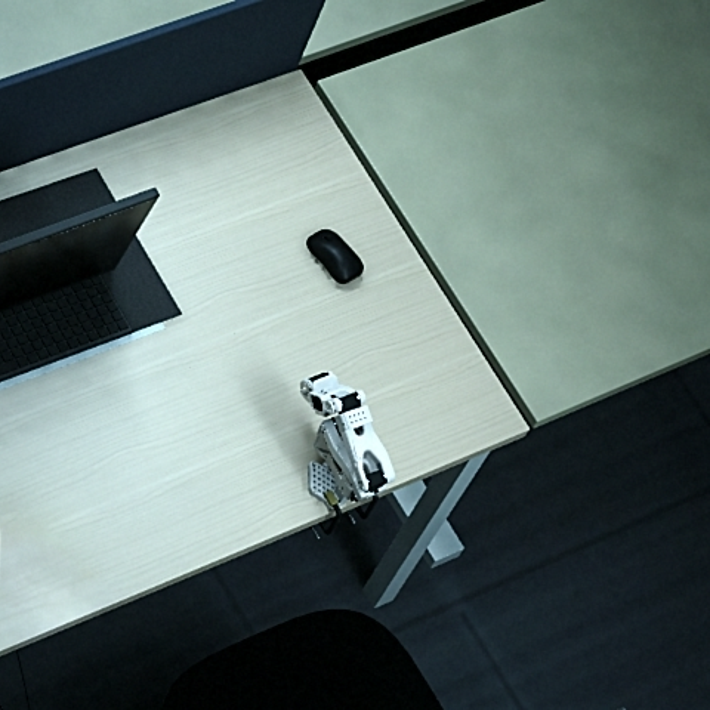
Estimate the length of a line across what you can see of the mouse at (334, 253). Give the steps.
Real size ≈ 10.9 cm
Edge pixels: (316, 232), (354, 278)
Size in pixels = √((354 - 316)² + (278 - 232)²) = 60 px
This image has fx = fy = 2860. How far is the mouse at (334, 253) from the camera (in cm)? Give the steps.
Depth = focal length × real size / size in pixels = 2860 × 10.9 / 60 = 519.6 cm
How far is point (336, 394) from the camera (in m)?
4.65
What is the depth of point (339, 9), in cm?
526.1
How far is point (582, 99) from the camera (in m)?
5.27
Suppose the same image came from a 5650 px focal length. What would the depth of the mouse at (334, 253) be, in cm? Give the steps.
Depth = focal length × real size / size in pixels = 5650 × 10.9 / 60 = 1026.4 cm
